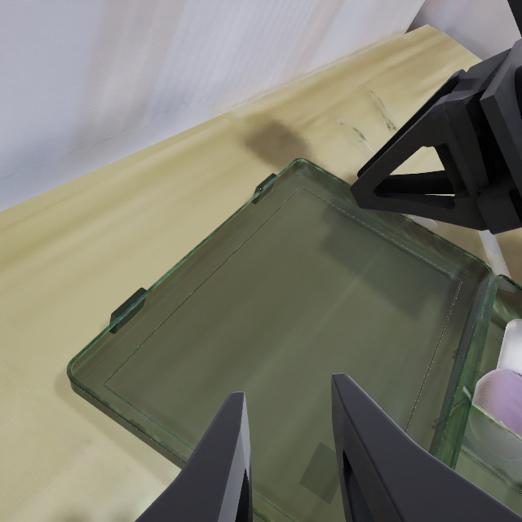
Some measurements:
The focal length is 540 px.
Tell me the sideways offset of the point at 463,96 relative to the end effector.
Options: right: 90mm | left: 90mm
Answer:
right: 90mm
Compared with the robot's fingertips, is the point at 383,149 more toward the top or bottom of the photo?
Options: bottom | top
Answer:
top
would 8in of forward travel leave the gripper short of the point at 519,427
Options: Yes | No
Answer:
No
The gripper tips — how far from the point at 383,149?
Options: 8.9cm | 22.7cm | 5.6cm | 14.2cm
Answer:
22.7cm
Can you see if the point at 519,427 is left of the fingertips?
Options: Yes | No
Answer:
No
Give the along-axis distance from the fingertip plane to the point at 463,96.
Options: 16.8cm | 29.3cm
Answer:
16.8cm
